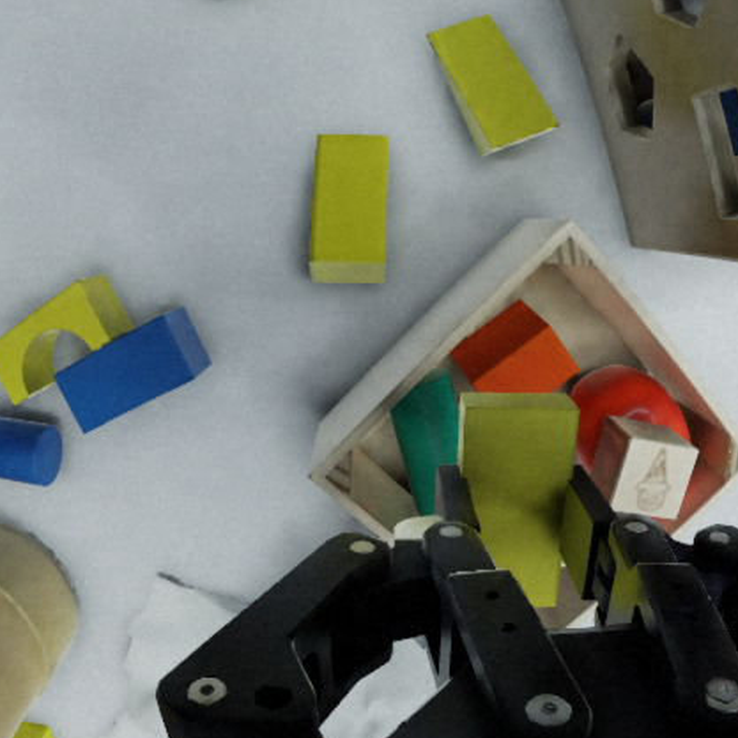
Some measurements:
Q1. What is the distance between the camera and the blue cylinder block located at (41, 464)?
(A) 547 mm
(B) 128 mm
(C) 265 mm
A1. C

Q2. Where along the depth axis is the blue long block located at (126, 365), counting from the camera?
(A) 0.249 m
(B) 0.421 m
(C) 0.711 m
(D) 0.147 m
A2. A

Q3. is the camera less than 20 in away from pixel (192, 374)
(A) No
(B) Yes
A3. B

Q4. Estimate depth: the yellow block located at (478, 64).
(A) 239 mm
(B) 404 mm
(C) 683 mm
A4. A

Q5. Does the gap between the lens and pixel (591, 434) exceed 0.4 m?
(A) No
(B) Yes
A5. A

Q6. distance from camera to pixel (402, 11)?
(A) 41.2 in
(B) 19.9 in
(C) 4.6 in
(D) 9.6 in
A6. D

